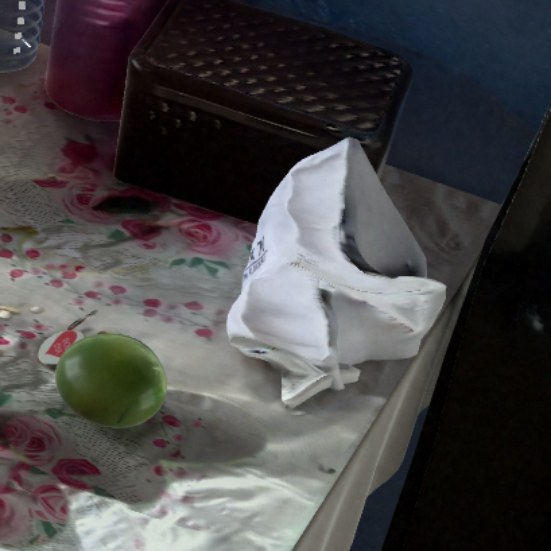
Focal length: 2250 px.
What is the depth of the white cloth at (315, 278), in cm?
176.9
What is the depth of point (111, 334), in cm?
165.1
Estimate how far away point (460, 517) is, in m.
1.93
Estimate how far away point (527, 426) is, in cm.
185.1
